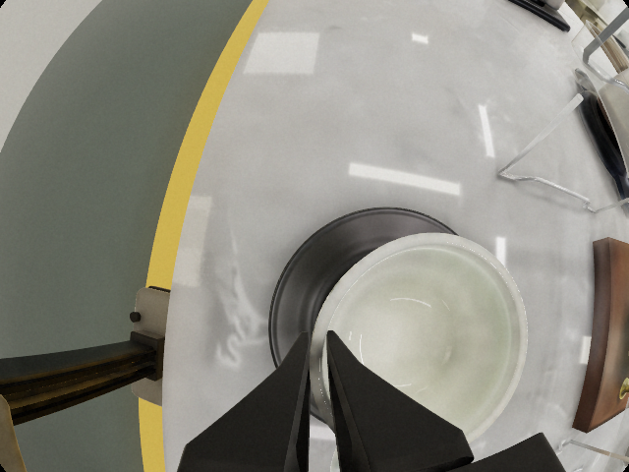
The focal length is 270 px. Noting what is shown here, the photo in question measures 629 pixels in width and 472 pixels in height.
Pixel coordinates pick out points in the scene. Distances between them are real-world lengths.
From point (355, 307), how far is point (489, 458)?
11.9 cm

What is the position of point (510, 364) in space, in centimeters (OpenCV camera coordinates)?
(9.6, 6.3, 9.5)

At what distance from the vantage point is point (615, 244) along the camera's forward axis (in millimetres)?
161

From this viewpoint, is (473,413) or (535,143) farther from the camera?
(535,143)

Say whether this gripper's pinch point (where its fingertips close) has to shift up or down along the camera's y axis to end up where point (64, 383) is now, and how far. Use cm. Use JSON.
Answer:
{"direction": "down", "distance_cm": 27.7}

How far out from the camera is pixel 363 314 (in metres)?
0.148

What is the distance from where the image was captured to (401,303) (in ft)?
0.497

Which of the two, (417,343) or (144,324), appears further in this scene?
(144,324)

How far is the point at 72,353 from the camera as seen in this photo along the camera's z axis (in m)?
0.435

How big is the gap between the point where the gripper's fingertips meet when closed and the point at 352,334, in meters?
0.043

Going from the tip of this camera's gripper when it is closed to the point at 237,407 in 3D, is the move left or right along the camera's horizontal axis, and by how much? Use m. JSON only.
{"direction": "left", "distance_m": 0.019}

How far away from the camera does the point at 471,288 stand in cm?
12.7

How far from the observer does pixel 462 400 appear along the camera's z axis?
0.363 feet

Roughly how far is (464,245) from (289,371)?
0.088 meters

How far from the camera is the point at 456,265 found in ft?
0.413

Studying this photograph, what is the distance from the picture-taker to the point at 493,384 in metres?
0.100

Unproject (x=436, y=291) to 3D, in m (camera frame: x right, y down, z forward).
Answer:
(0.073, 0.033, 0.146)

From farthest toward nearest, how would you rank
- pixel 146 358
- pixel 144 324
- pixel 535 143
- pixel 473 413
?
pixel 144 324 > pixel 146 358 > pixel 535 143 > pixel 473 413

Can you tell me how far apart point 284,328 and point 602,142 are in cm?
46.3

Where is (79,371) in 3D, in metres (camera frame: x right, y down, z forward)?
(-0.535, 0.307, 0.384)

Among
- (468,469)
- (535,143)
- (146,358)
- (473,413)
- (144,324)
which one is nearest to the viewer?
(468,469)

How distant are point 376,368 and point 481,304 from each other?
0.071 metres

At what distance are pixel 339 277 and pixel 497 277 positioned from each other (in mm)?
99

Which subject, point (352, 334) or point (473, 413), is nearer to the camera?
point (473, 413)

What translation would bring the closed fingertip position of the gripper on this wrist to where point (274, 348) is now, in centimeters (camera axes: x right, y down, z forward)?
(-2.6, 2.3, 4.4)

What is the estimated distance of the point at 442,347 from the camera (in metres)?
0.142

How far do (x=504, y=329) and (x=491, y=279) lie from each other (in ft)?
0.099
